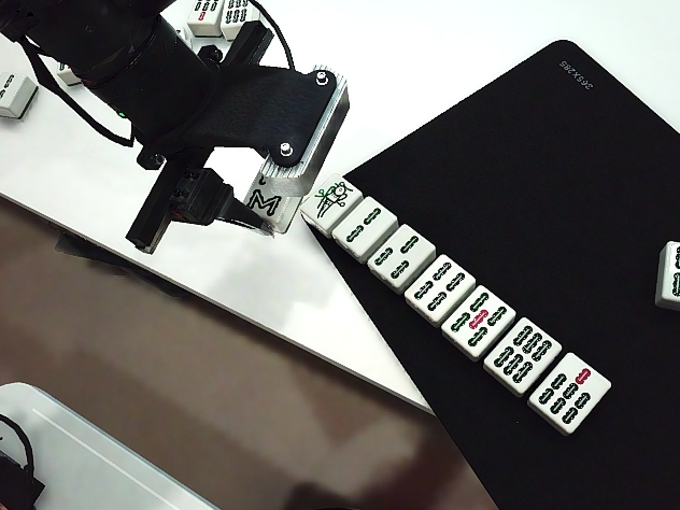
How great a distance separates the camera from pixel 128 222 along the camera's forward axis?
536 mm

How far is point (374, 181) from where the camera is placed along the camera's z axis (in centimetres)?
49.7

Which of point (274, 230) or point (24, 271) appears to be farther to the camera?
point (24, 271)

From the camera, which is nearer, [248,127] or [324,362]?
[248,127]

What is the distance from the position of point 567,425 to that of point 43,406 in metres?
0.406

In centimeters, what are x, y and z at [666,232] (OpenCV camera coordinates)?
(24.3, -1.6, 43.2)

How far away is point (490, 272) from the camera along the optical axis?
445 mm

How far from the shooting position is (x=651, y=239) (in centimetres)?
43.2

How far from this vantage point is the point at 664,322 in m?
0.407

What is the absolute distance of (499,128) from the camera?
0.494 metres

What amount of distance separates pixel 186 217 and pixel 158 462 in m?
1.015

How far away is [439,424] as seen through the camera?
1.130m

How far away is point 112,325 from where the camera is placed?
1356 mm

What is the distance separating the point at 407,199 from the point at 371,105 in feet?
0.356

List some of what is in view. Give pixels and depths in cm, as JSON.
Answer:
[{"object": "white mahjong tile", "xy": [677, 292], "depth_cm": 39.2}]

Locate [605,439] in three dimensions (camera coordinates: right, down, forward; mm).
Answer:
(176, 122, 385)

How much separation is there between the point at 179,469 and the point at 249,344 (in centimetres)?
28.9

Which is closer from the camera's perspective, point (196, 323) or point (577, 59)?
point (577, 59)
